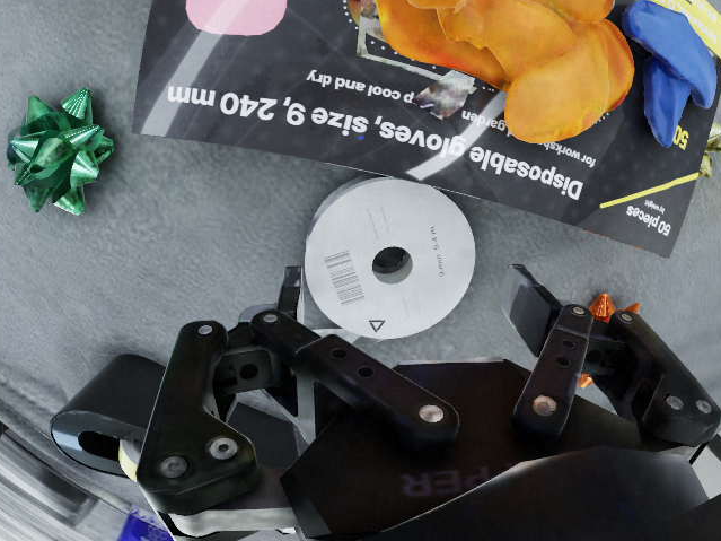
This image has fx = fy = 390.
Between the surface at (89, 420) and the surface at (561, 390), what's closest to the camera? surface at (561, 390)
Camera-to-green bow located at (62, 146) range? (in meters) 0.140
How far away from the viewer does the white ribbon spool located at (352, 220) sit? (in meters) 0.175
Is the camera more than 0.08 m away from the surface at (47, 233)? yes
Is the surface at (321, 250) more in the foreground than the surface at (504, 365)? no
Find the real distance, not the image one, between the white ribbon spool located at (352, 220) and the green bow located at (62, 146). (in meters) 0.144
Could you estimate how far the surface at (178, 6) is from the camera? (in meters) 0.099
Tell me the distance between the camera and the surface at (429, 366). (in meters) 0.098
